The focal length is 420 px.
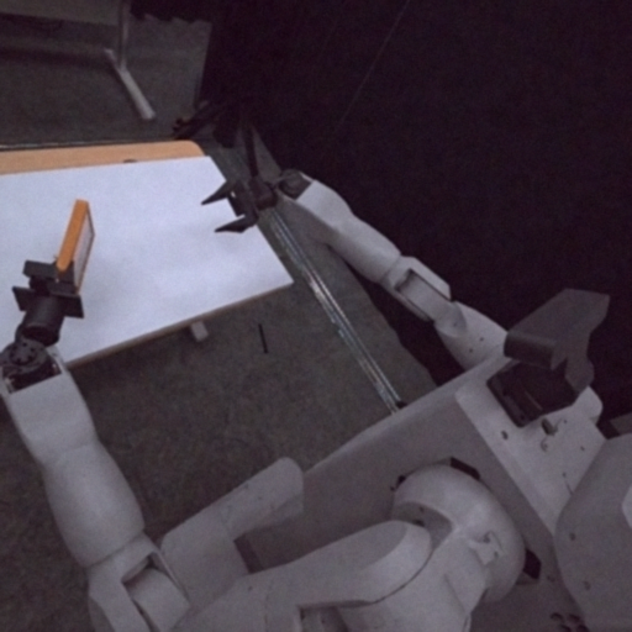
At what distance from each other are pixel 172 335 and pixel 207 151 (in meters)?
1.25

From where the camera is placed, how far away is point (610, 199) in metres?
1.44

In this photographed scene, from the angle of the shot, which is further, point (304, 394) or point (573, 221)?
point (304, 394)

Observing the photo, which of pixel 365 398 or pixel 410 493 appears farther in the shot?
pixel 365 398

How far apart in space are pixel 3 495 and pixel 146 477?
1.324 feet

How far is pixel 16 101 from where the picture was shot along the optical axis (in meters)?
2.04

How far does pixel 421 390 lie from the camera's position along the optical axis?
223.8 centimetres

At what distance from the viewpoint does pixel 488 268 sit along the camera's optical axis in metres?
1.80

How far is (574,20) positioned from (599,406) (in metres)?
1.36

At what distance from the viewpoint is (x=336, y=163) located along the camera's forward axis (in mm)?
2292

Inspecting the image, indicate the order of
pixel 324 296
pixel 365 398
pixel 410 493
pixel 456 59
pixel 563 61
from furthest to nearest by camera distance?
pixel 324 296 → pixel 365 398 → pixel 456 59 → pixel 563 61 → pixel 410 493

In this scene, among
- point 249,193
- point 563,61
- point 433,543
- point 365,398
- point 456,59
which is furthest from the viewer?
point 365,398

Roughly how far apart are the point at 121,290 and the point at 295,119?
5.983 ft

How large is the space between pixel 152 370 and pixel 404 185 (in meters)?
1.41

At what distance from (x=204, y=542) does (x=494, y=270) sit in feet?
4.87

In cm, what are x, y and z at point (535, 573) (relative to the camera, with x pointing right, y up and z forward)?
(24.0, -28.2, 46.1)

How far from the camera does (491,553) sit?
0.43 m

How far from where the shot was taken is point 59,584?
4.015ft

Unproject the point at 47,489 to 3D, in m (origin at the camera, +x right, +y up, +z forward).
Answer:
(-0.394, -0.254, 0.617)

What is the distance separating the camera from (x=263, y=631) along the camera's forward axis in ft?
1.51

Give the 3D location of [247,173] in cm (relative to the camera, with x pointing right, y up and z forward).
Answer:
(-39.9, 83.1, 245.2)

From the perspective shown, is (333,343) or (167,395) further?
(333,343)

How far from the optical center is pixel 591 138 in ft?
4.77
